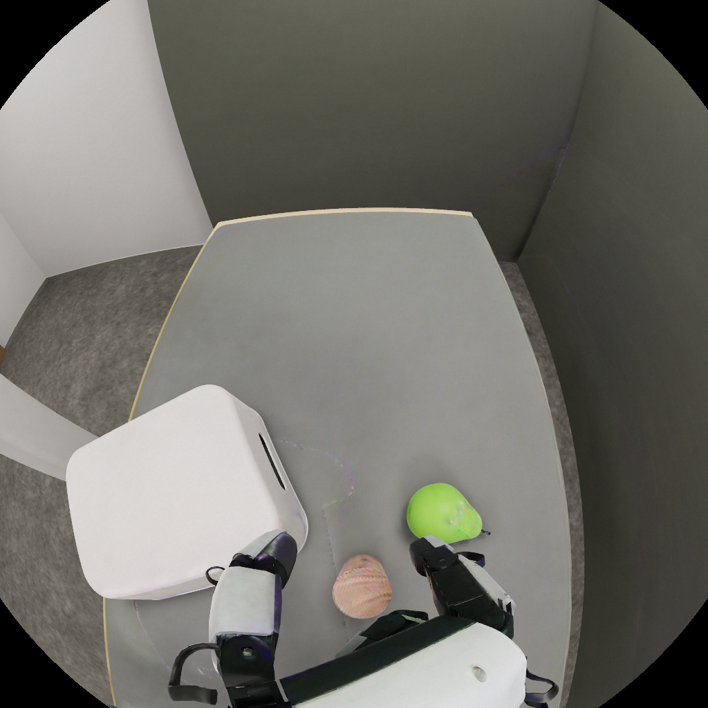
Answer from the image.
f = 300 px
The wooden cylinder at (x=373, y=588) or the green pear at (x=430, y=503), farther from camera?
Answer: the green pear
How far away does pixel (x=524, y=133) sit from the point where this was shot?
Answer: about 37.9 inches
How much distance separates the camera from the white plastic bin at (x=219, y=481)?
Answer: about 9.0 inches
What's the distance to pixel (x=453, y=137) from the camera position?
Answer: about 41.8 inches
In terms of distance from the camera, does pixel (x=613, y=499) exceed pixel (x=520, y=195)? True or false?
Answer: false
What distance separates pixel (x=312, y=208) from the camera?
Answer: about 57.5 inches
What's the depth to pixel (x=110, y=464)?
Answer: about 9.0 inches
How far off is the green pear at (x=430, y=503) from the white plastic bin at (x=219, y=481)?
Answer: about 7.5 inches
